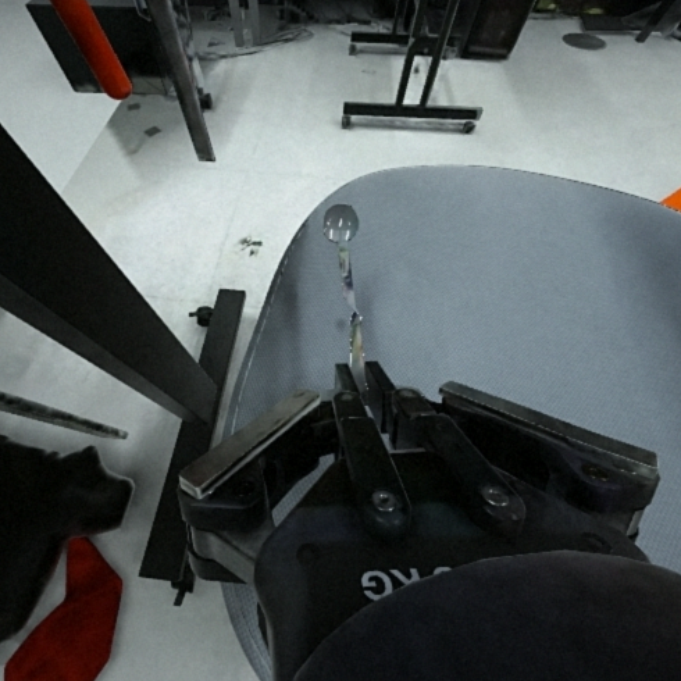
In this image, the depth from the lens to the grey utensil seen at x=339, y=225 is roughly 215 mm.
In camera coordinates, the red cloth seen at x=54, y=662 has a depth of 468 mm.
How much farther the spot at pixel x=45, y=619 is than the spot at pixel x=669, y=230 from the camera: 178 mm.
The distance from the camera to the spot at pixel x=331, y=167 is 1206 mm.
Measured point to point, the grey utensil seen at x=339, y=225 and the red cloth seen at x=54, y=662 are 826 mm apart.
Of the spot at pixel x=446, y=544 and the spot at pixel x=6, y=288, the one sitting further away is the spot at pixel x=6, y=288.
